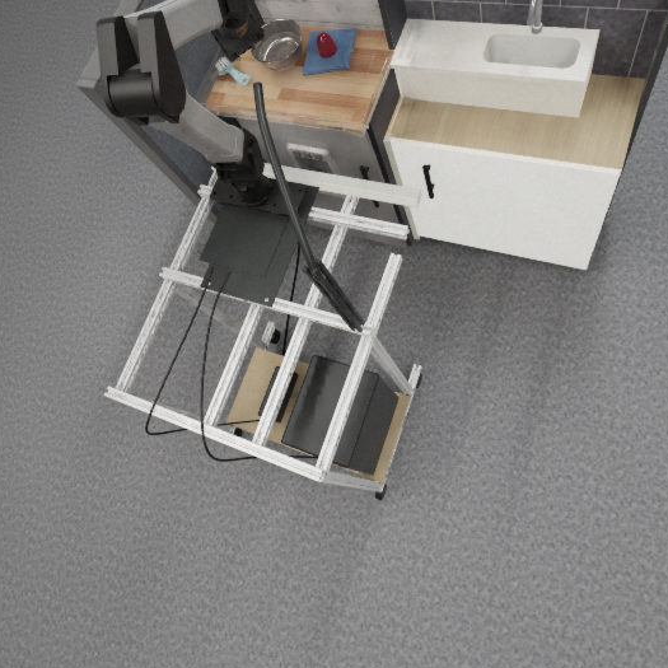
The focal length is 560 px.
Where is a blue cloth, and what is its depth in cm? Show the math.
Pixel: (326, 66)
Edge pixels: (306, 53), (353, 50)
Apparent size = √((353 - 306)² + (53 - 50)²) = 47 px
True size ≈ 10.4 cm
Distance from the camera = focal length × true size / apparent size = 560 × 10.4 / 47 = 123.9 cm
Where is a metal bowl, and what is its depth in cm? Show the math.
Pixel: (283, 54)
Edge pixels: (267, 68), (291, 20)
Apparent size = √((291 - 267)² + (68 - 20)²) = 54 px
True size ≈ 11.8 cm
Distance from the camera = focal length × true size / apparent size = 560 × 11.8 / 54 = 122.4 cm
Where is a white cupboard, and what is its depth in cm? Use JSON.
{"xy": [482, 206], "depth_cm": 133.1}
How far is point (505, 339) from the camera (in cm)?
147.9
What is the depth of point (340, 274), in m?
1.680
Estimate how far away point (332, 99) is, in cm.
114.4
